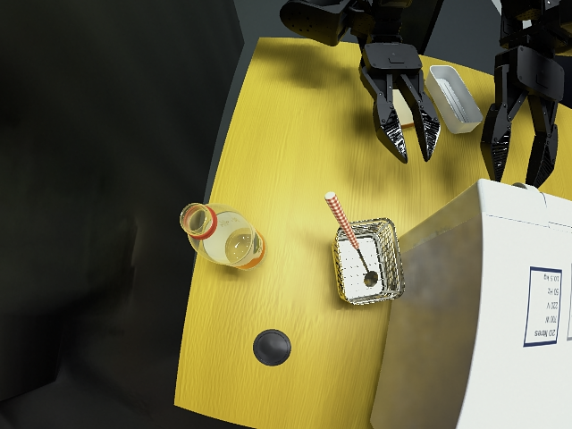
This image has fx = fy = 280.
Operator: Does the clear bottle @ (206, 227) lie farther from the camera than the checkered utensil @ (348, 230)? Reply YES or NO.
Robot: NO.
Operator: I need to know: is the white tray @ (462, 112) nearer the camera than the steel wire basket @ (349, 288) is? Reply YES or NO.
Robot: NO.
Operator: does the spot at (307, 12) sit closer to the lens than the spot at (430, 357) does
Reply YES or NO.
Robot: NO.
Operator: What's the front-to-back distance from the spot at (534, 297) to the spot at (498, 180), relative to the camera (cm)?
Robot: Depth difference is 10.6 centimeters.
